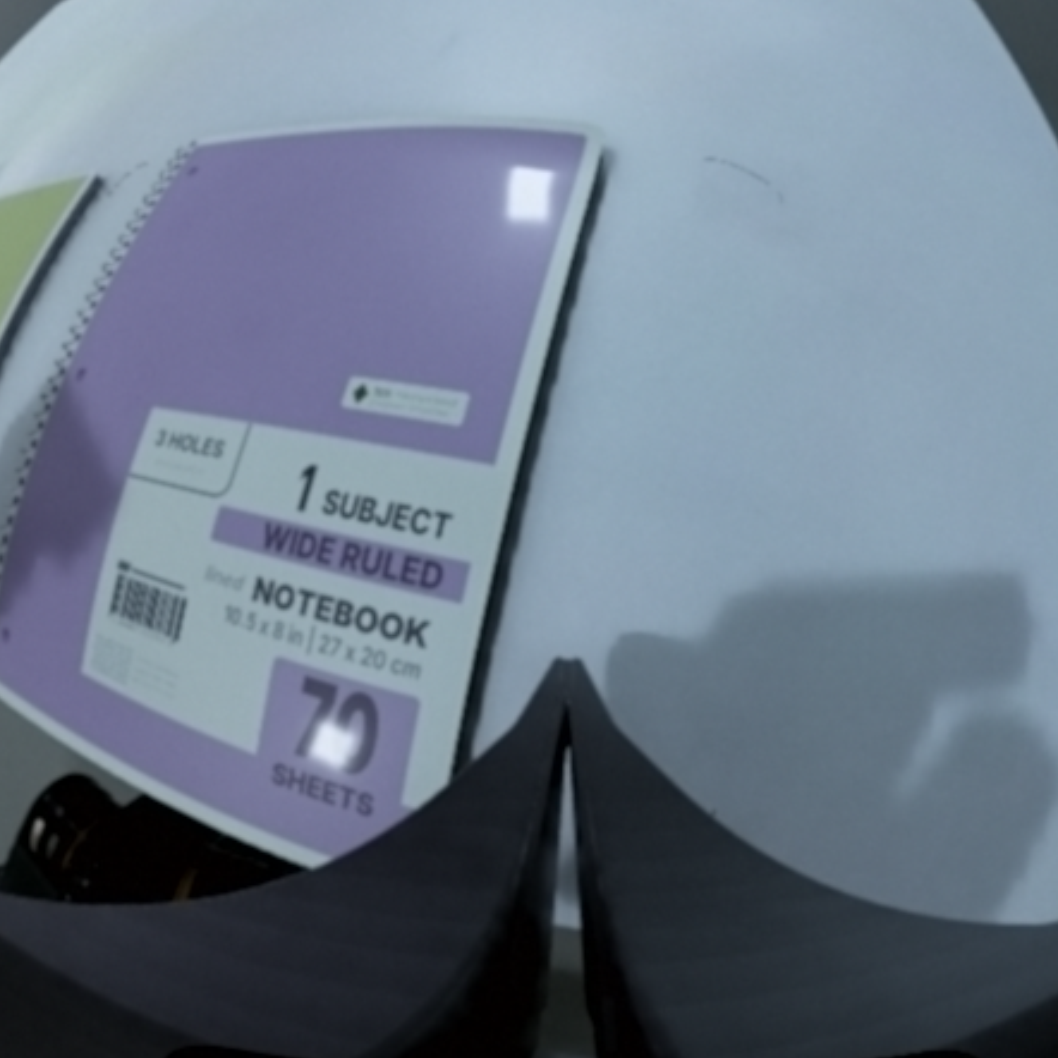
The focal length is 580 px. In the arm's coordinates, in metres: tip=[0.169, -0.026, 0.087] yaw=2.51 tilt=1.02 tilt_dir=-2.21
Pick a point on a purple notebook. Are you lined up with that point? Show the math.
Purple notebook: pixel (250, 537)
Going straight down, the gripper lands at: (567, 667)
Error right in the image ≈ -0.092 m
Error up in the image ≈ 0.033 m
Image right, in the arm's axes = (cos(yaw), sin(yaw)) = (cos(2.51), sin(2.51)) = (-0.807, 0.590)
Image up, in the arm's axes = (-sin(yaw), cos(yaw)) = (-0.590, -0.807)
Move = error right × image right + error up × image up = -0.092 × (-0.807, 0.590) + 0.033 × (-0.590, -0.807) = (0.055, -0.081) m
Goal = tip + move = (0.169, -0.026) + (0.055, -0.081) = (0.224, -0.107) m
Length of the move = √(0.055² + (-0.081)²) = 0.098 m
Lined up (within 0.02 m)? 0.098 ≥ 0.02, so no
